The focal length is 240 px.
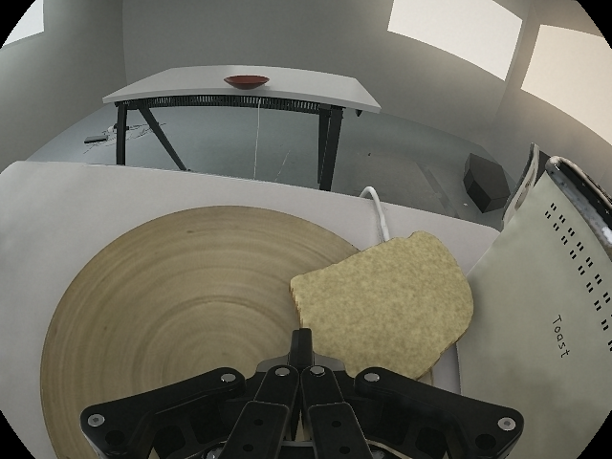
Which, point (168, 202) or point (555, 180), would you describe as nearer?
point (555, 180)

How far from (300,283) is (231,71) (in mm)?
1160

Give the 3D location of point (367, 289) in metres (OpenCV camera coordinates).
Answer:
(0.045, 0.044, 0.172)

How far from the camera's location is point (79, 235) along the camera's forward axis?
0.204m

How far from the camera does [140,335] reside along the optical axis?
0.475 feet

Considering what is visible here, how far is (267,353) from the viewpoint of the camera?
0.158 metres

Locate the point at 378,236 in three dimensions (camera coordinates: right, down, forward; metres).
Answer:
(0.082, 0.008, 0.270)

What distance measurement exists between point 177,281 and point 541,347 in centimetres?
26.5

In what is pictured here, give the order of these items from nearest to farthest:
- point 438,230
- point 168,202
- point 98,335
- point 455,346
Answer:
point 98,335, point 455,346, point 168,202, point 438,230

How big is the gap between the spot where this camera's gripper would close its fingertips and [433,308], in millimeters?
103

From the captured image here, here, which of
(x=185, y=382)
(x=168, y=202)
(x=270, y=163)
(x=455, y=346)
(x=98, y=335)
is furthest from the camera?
(x=270, y=163)

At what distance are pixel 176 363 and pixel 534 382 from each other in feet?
0.764

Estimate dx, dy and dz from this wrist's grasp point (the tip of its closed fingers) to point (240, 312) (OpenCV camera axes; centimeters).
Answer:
(-4.9, 0.2, 5.7)

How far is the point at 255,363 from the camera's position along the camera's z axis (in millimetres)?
151

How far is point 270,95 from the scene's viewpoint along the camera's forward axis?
709mm

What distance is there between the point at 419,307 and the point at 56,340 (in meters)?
0.285

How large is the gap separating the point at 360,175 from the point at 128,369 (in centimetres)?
184.7

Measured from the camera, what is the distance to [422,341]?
0.141 metres

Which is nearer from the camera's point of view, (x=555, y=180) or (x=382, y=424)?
(x=382, y=424)

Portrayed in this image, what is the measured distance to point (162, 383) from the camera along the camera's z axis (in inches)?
4.95

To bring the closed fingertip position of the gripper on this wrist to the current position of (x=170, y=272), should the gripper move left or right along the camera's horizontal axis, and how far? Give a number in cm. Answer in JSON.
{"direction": "left", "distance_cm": 11.4}

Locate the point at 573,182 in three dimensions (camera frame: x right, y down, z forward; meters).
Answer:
(0.158, -0.028, 0.080)

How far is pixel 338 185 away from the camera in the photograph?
65.27 inches

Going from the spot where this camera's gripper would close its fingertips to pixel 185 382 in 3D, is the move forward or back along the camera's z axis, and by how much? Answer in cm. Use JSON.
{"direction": "back", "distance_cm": 5.8}

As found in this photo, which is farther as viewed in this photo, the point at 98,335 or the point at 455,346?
the point at 455,346

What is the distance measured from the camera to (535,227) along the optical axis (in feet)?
0.365

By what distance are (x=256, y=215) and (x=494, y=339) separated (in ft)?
0.759
